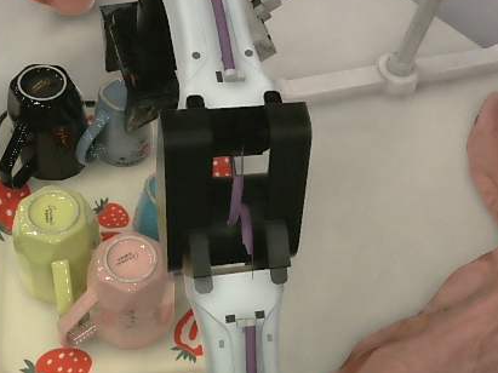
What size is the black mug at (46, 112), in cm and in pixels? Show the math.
True span ≈ 12.9 cm
Edge pixels: (41, 180), (51, 65)
Span in pixels = √((51 − 41)² + (180 − 65)²) = 115 px
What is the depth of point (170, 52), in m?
0.659
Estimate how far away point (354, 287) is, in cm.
76.4
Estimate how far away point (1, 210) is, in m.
0.733
